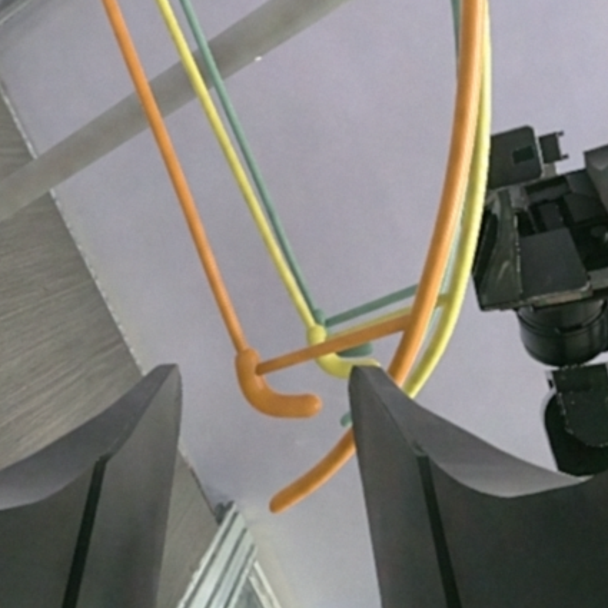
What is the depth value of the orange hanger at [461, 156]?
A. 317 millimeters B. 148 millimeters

B

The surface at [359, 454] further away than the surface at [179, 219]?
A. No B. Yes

A

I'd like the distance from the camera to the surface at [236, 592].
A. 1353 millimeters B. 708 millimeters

B

